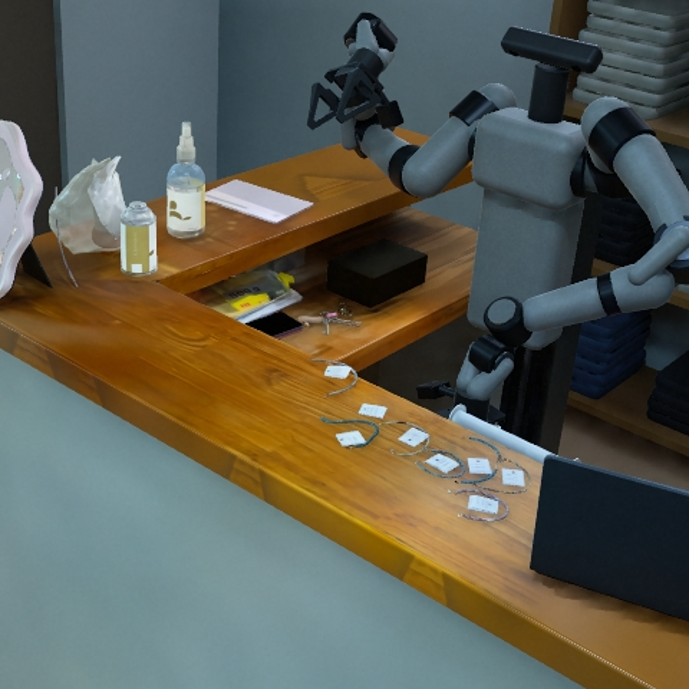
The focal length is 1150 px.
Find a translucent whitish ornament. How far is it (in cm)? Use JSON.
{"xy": [101, 207], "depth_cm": 203.4}
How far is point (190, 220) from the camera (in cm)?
219.7
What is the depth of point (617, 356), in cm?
359.8
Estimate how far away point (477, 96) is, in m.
2.055
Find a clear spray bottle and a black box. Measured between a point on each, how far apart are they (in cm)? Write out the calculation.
Clear spray bottle: pixel (181, 216), depth ~ 219.1 cm
Black box: pixel (368, 267), depth ~ 247.3 cm
Gap across the image ~ 37.1 cm
Depth gap = 247.3 - 219.1 = 28.2 cm
Distance = sqrt(gap across the image**2 + depth gap**2) = sqrt(37.1**2 + 28.2**2) = 46.6 cm
